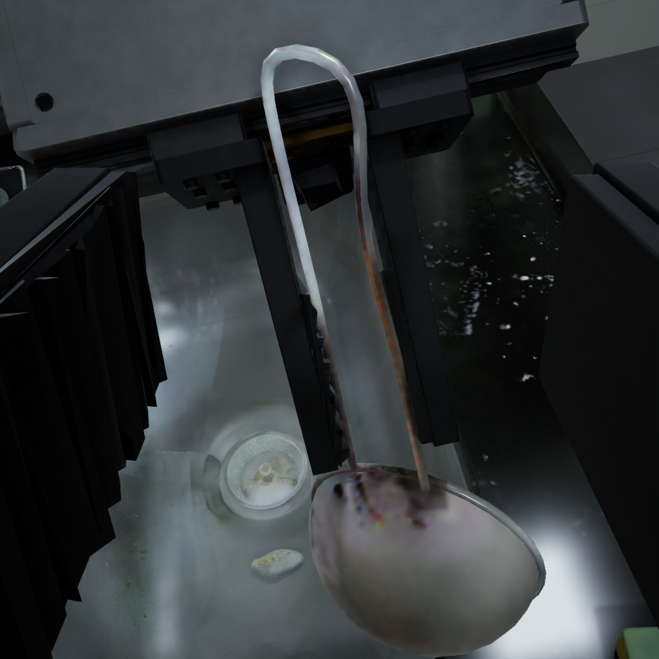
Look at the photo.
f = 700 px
Judging by eye, the sink drain strainer at 304,454 is 59.1 centimetres from the camera.
Ranking the point at 620,451 and the point at 376,616 by depth, the farther comes out as the point at 376,616.
The distance between the lens and the round metal utensil at 414,533 is 18.7 centimetres.
